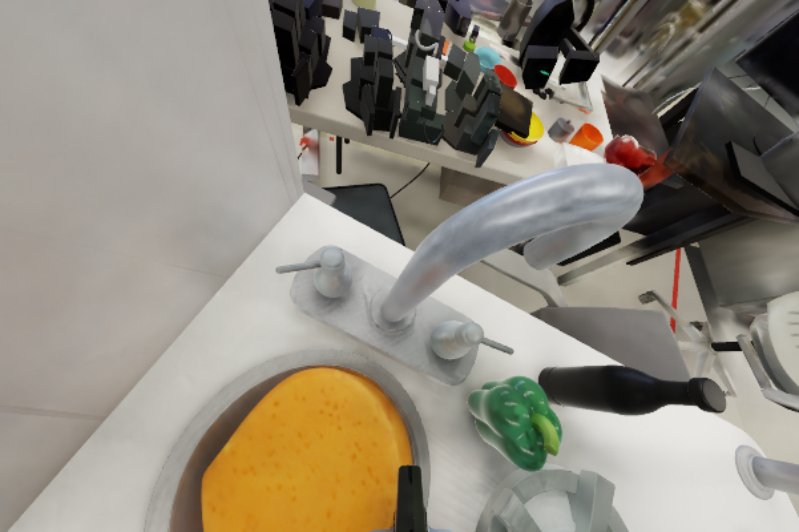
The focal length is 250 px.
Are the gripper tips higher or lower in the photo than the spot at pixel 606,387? lower
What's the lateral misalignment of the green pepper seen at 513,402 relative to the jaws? right by 65 millimeters
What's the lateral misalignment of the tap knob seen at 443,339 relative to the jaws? right by 24 millimeters
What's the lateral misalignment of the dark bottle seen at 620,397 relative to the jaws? right by 134 millimeters
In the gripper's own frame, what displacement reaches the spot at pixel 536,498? right by 94 millimeters; down by 67 millimeters; forward by 70 millimeters
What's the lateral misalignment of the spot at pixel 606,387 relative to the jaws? right by 130 millimeters
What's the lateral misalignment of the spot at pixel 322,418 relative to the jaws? left by 55 millimeters
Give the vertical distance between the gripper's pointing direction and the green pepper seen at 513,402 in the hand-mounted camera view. up by 19 millimeters
